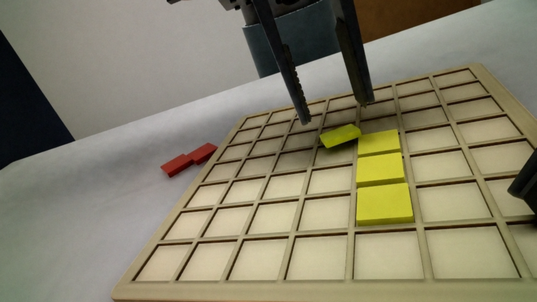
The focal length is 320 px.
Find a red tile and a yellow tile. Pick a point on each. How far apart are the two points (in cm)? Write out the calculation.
Red tile: pixel (210, 148), depth ~ 30.2 cm
Yellow tile: pixel (341, 133), depth ~ 22.2 cm
Offset in the image plane ~ 10.6 cm
Depth offset = 30.2 - 22.2 = 8.0 cm
Straight-line distance = sqrt(offset in the image plane**2 + depth offset**2) = sqrt(10.6**2 + 8.0**2) = 13.3 cm
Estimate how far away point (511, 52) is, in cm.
27.9
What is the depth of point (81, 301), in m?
0.183
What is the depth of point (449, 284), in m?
0.113
